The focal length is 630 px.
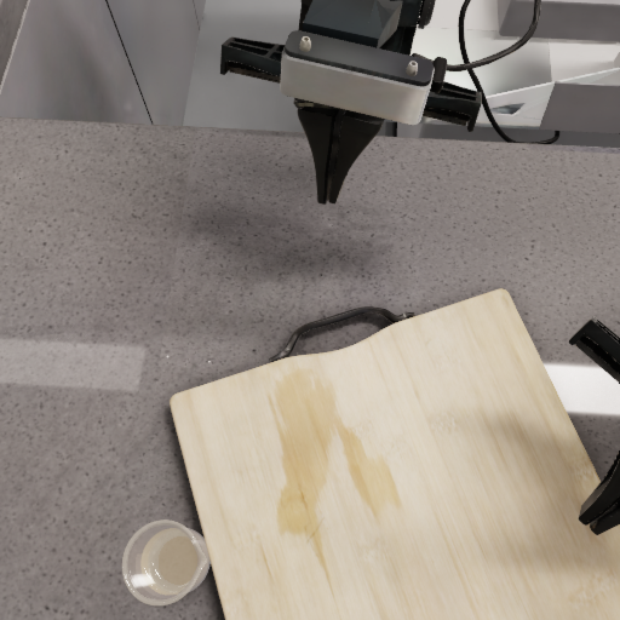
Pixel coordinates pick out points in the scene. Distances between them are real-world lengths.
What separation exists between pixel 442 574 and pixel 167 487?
202 millimetres

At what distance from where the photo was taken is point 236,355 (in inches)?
19.45

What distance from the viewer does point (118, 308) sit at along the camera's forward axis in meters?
0.509

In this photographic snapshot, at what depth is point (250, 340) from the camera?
498 millimetres

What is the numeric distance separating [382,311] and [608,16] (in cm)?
46.9

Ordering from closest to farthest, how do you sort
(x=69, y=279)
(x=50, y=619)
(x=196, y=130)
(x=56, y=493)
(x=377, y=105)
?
1. (x=377, y=105)
2. (x=50, y=619)
3. (x=56, y=493)
4. (x=69, y=279)
5. (x=196, y=130)

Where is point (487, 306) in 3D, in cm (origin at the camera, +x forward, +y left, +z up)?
(48.7, -13.8, 0.2)

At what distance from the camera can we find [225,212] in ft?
1.771

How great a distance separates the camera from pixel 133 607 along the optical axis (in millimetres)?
430

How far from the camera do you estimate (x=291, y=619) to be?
0.410m

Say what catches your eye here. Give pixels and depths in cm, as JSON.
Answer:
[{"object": "clear beaker", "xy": [150, 556], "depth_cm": 41.8}]

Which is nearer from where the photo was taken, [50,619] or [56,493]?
[50,619]

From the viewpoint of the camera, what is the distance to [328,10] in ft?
1.036

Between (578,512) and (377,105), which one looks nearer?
(377,105)

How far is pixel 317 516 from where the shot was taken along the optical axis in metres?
0.433

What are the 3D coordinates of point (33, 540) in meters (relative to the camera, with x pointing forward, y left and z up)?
(0.446, 0.197, -0.164)

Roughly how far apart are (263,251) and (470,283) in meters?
0.173

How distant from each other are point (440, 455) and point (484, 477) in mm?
34
